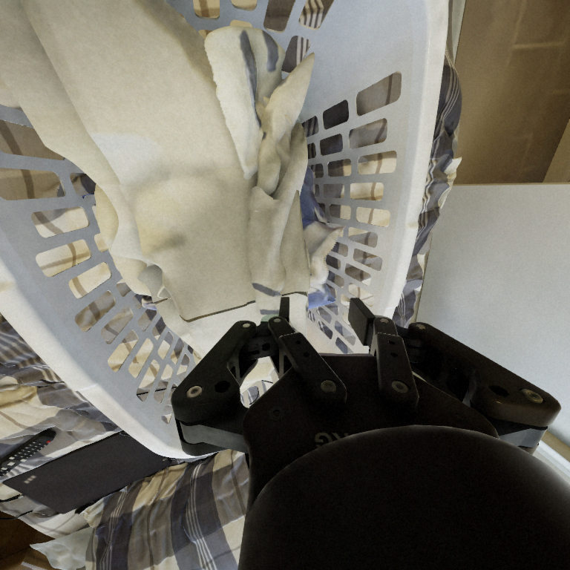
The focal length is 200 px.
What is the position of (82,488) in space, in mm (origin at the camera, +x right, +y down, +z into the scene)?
(-650, 652, 634)

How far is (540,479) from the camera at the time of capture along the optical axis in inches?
1.21

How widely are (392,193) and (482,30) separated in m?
1.035

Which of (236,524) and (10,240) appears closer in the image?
(10,240)

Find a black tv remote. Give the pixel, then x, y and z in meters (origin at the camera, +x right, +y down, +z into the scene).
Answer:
(40,442), at (-0.598, 0.385, 0.484)

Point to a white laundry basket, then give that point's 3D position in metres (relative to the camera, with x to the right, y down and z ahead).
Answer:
[412, 35], at (0.112, -0.219, 0.174)

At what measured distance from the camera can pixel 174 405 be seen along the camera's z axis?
6.9 cm

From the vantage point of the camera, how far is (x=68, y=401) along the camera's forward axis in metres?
0.464

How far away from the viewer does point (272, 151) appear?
14.2 centimetres

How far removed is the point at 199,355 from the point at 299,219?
0.234 meters

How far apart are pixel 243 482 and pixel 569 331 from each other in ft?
3.906

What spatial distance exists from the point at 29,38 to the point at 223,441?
23.9 centimetres

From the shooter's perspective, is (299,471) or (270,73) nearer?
(299,471)

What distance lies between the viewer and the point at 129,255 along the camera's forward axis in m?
0.185

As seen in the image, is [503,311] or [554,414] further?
[503,311]

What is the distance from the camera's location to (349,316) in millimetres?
166

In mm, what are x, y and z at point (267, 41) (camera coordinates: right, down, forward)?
(-11, -147, 120)

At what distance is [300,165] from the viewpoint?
15.2 centimetres

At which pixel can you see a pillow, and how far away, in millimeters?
(70, 550), 693 millimeters

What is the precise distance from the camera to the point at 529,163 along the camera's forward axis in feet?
3.301
